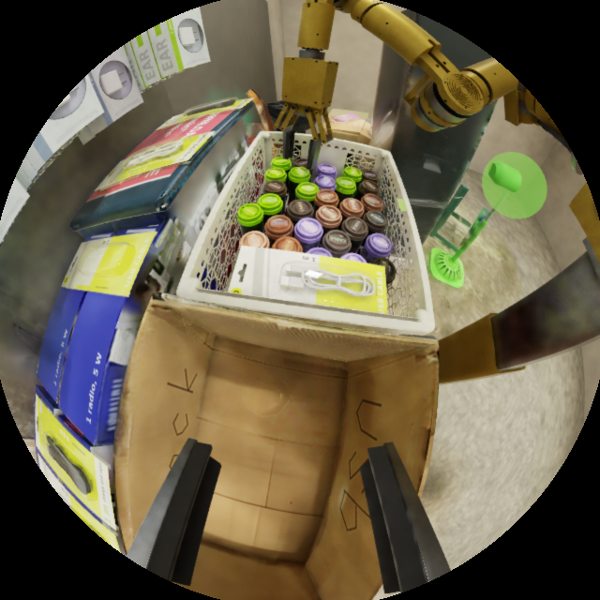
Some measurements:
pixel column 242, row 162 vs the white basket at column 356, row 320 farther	pixel column 242, row 162
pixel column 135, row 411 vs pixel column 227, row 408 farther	pixel column 227, row 408
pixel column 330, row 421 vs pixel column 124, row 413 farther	pixel column 330, row 421
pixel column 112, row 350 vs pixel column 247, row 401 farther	pixel column 247, row 401
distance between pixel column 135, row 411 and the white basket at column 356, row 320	26.8 centimetres
